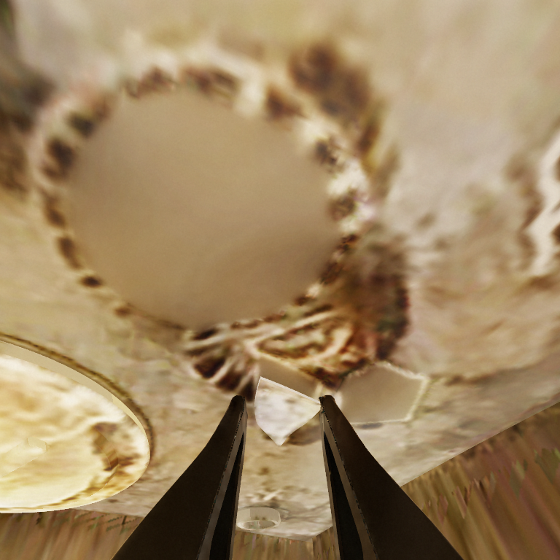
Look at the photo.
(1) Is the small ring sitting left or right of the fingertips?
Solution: Left
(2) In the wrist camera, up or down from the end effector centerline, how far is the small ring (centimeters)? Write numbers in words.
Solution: Down by thirteen centimetres
